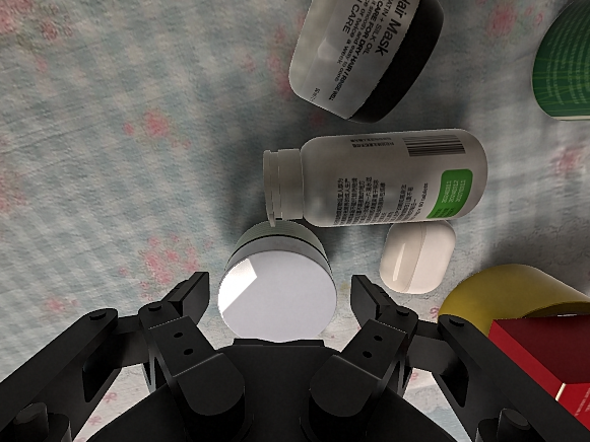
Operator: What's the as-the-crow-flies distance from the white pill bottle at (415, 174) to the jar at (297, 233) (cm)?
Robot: 7 centimetres.
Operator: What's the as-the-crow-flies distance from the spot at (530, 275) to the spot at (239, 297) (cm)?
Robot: 20 centimetres.
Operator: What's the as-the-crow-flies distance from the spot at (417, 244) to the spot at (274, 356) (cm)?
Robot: 12 centimetres.
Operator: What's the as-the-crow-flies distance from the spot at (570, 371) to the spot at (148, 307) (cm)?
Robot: 19 centimetres.
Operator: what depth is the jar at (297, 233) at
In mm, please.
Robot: 141 millimetres.
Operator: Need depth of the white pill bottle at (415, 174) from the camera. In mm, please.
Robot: 106 millimetres.
